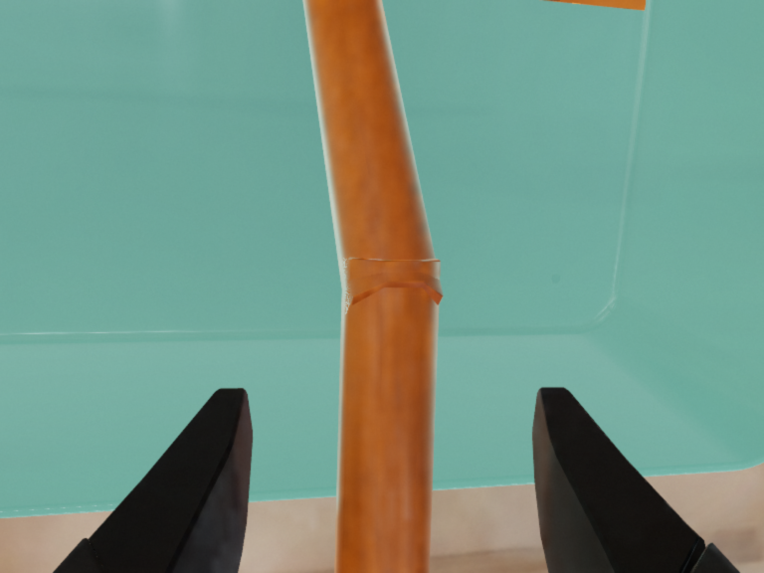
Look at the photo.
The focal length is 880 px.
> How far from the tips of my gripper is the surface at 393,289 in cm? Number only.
1.9
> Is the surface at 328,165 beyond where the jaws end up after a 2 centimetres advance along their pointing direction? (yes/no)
yes
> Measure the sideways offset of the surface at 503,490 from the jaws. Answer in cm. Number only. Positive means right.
+3.2
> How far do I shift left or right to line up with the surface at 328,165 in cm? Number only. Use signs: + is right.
-1.0
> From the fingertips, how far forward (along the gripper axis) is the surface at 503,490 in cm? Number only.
7.2
